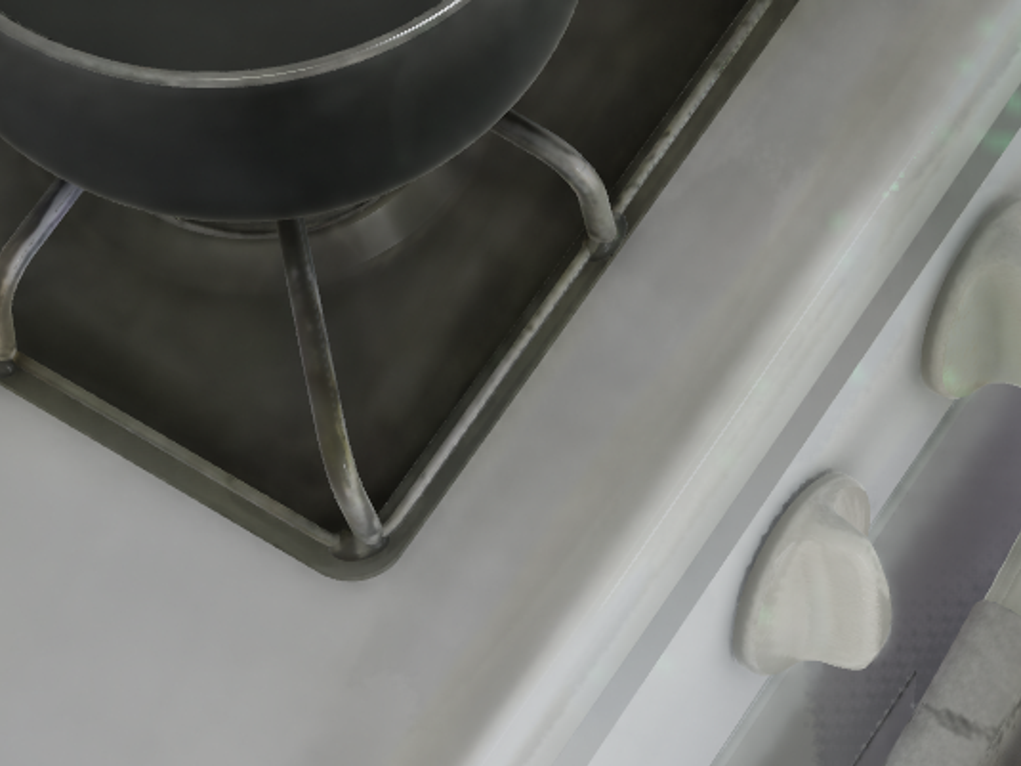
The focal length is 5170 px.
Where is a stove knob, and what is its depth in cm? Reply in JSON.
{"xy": [821, 608], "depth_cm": 129.8}
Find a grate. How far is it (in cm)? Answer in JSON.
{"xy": [35, 228], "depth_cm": 123.2}
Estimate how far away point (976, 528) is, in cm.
148.7
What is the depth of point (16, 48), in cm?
116.5
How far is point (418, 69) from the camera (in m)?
1.175
